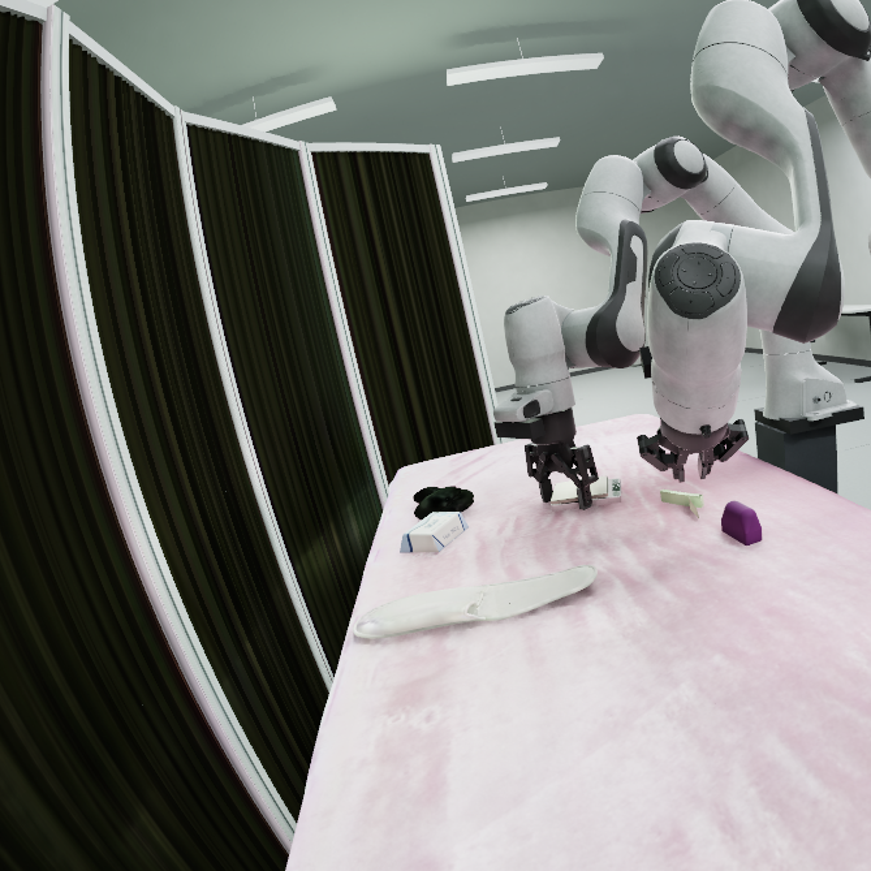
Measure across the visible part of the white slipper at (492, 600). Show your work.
True size ≈ 28.1 cm
Edges: (354, 625), (590, 583)
Size in pixels = √((590 - 354)² + (625 - 583)²) = 240 px
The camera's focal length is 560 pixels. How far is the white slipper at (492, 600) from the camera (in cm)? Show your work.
Distance from the camera = focal length · true size / size in pixels = 560 · 28.1 / 240 = 65.6 cm
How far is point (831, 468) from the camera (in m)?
1.093
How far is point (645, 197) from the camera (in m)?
0.894
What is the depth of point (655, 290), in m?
0.406
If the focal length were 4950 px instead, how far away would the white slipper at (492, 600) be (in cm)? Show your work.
Distance from the camera = focal length · true size / size in pixels = 4950 · 28.1 / 240 = 579.6 cm
